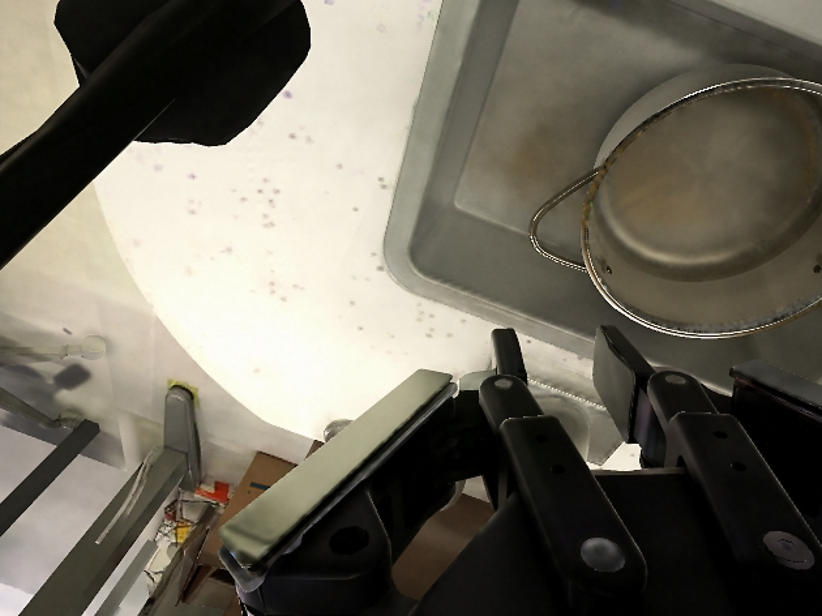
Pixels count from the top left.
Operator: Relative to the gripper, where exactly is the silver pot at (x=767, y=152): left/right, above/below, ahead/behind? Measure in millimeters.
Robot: 130 right, then 58 up, then 117 forward
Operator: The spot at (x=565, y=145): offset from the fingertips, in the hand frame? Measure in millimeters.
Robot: 29 right, then 61 up, then 141 forward
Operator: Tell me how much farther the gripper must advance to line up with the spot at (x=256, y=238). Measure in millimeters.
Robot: 124
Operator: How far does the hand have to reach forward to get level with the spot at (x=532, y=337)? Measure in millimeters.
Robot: 105
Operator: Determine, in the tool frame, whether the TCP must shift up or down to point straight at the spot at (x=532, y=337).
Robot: down
